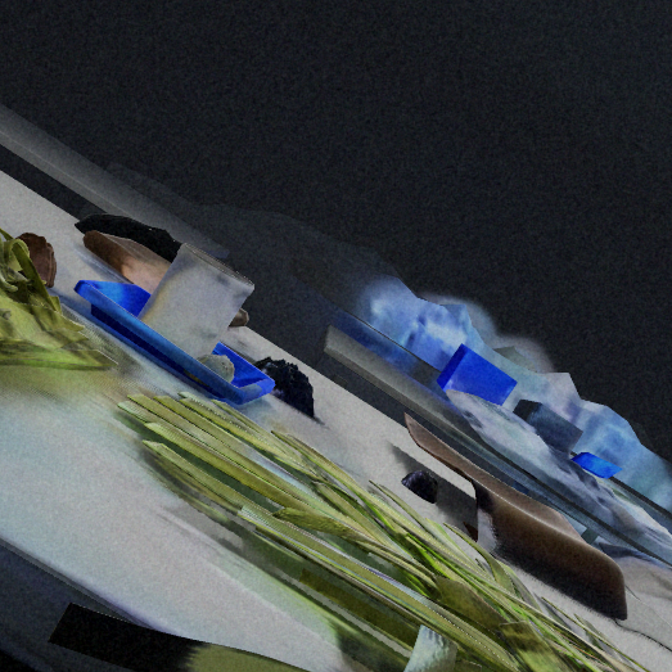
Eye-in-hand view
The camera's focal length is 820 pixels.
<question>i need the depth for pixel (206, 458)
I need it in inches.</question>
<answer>30.0 in</answer>
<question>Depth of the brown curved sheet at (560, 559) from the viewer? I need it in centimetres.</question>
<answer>124.5 cm</answer>
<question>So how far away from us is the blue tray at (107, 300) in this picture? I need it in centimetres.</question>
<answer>109.8 cm</answer>
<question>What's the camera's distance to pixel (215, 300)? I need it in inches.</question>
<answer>45.8 in</answer>
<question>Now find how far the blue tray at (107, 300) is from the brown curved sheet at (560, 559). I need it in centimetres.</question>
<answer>76.6 cm</answer>
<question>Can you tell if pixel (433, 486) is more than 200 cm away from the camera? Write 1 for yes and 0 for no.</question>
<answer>0</answer>
